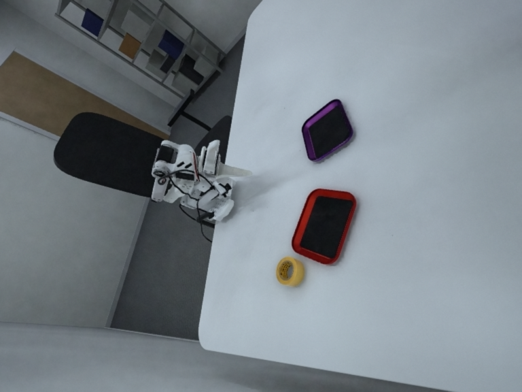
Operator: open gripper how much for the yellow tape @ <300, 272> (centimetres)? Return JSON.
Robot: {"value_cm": 4.5}
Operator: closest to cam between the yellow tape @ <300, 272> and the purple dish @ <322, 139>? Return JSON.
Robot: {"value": "yellow tape"}
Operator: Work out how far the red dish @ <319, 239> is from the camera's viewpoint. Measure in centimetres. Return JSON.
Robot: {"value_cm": 38.0}
